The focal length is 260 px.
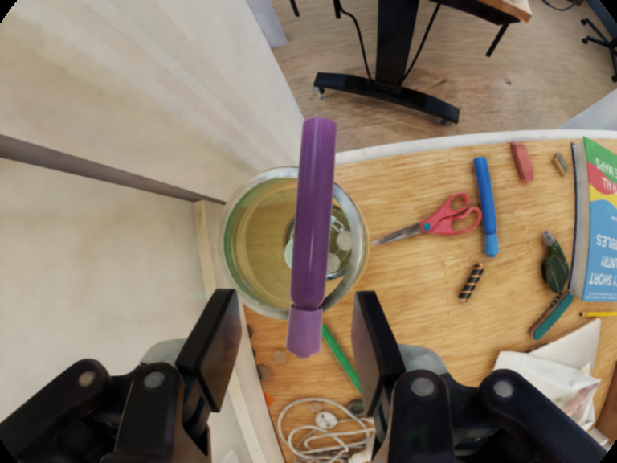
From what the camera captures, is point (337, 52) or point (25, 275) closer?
point (25, 275)

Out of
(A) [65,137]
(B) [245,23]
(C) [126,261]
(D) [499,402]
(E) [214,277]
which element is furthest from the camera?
(E) [214,277]

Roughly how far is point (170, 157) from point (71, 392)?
4.65 inches

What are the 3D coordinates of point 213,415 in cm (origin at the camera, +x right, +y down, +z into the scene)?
(-10.4, 20.1, 21.7)

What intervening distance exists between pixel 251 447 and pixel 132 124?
376 millimetres

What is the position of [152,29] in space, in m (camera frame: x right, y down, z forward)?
(-0.052, -0.068, 0.055)

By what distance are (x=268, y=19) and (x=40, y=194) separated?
1.277 meters

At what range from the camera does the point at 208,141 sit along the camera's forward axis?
11.5 cm

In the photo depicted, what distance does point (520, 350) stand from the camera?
0.796 feet

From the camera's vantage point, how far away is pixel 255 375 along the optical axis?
0.303 meters

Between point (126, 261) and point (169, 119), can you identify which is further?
point (126, 261)

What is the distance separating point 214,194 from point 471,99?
1.257 meters

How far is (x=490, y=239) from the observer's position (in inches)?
9.75

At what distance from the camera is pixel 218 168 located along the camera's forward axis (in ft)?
0.495

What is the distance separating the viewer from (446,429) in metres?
0.031

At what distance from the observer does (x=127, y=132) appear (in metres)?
0.083

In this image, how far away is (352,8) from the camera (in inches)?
41.45
